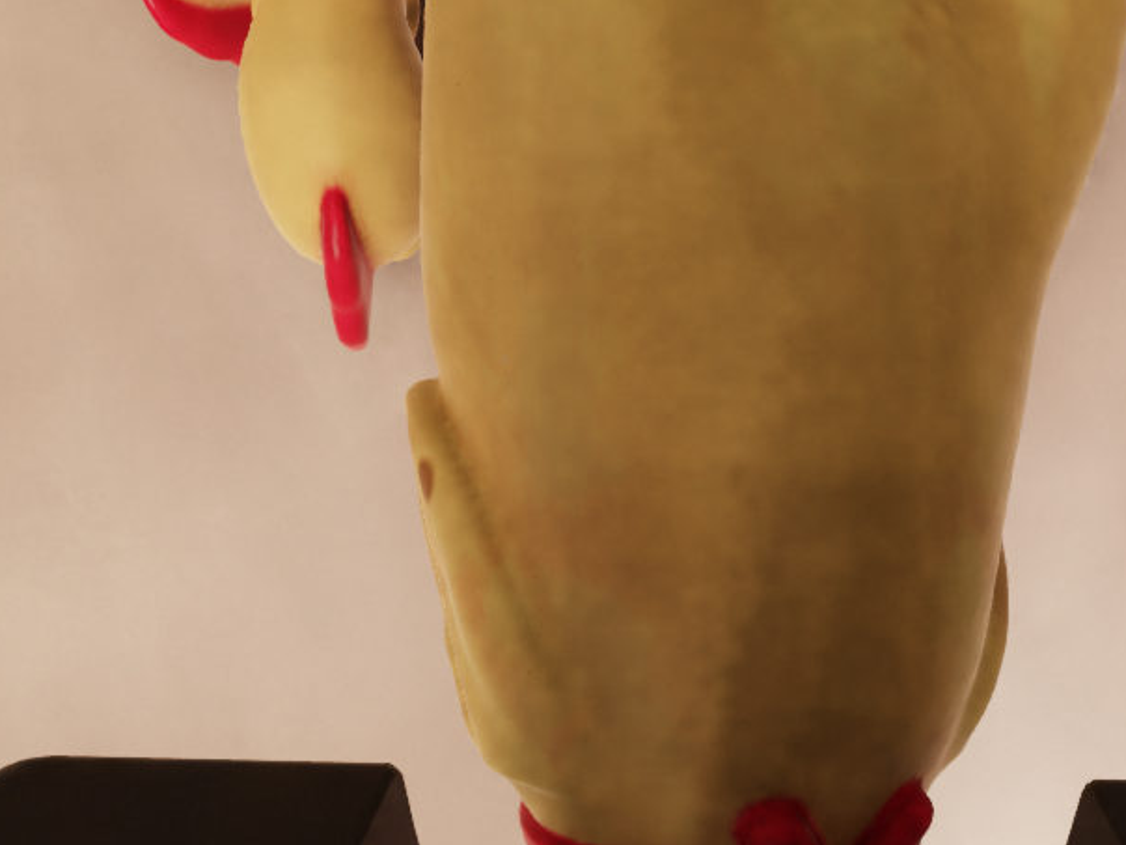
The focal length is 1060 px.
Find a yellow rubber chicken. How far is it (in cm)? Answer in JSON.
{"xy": [800, 304], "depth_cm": 10.3}
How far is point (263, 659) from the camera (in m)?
0.279
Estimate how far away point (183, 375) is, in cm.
27.0
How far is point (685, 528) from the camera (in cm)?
10.3
